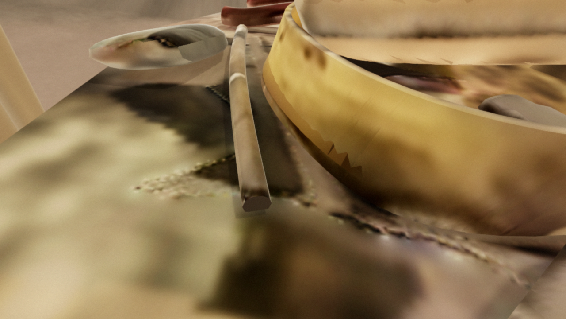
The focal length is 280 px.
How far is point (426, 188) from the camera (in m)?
0.09
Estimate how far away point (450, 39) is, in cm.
10.4
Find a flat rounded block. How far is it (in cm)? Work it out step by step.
Position in the image: (170, 52)
Edge pixels: (90, 58), (226, 38)
Size in the image = sqrt((226 - 90)^2 + (58 - 38)^2) = 137 px
Physical size: about 7.8 cm
Depth = focal length * physical size / size in the image = 280 * 7.8 / 137 = 15.9 cm
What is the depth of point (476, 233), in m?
0.09
